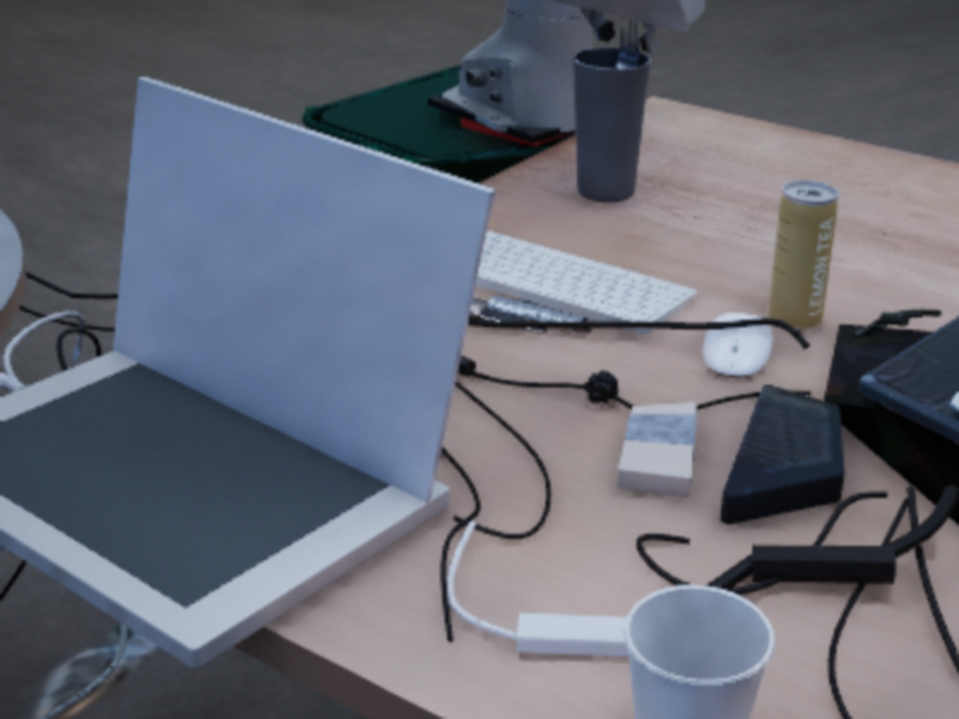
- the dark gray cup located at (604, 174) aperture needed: 0.075 m
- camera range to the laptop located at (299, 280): 0.998 m
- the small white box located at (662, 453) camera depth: 1.044 m
